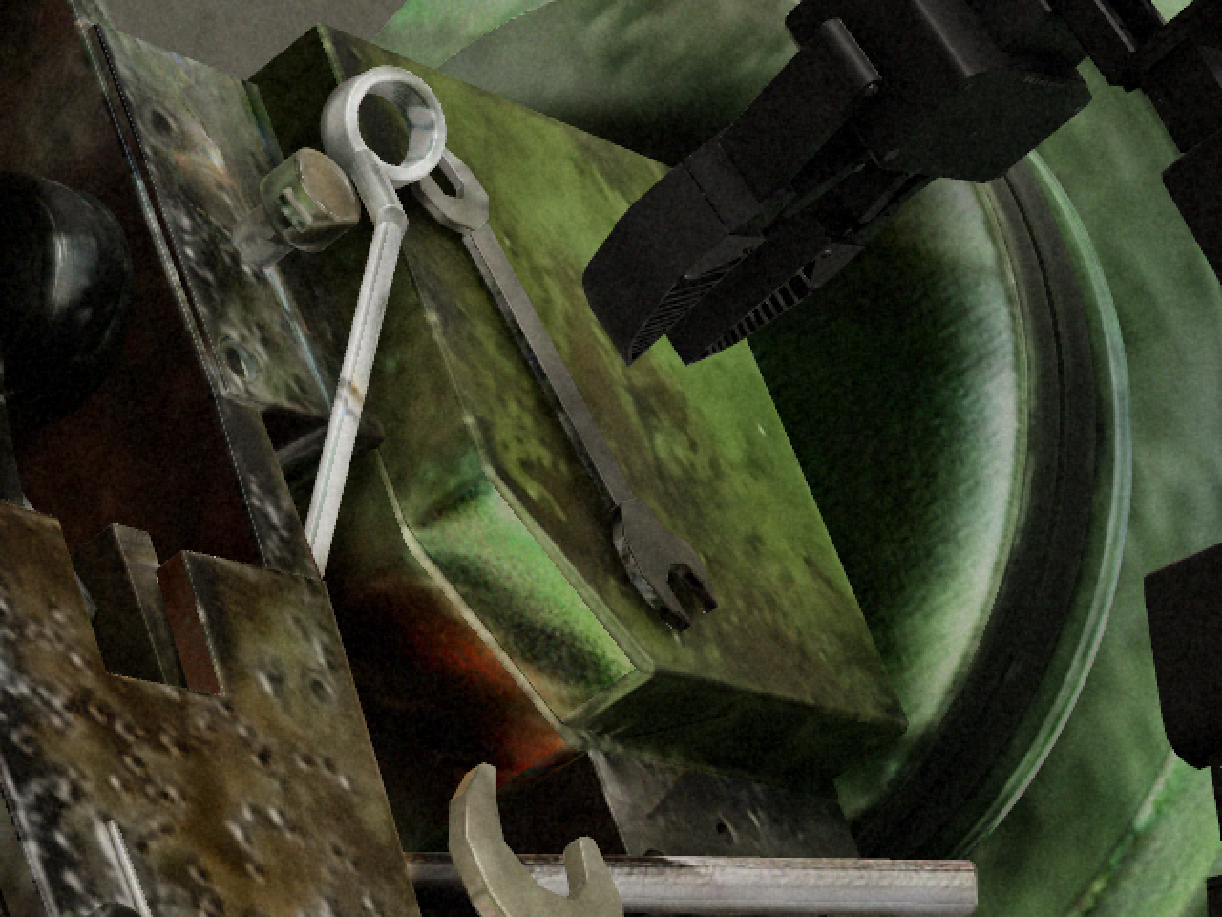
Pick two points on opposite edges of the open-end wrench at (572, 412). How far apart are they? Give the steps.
Physical size ≈ 13.7 cm
Edge pixels: (446, 195), (668, 575)
Size in the image = √((668 - 446)² + (575 - 195)²) = 440 px
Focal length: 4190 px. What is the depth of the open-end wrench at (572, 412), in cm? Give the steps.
Depth = focal length × physical size / size in the image = 4190 × 13.7 / 440 = 130.5 cm
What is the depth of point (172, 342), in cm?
121.3
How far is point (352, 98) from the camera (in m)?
1.254
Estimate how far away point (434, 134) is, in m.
1.269
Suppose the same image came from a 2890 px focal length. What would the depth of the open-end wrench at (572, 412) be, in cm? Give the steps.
Depth = focal length × physical size / size in the image = 2890 × 13.7 / 440 = 90.0 cm
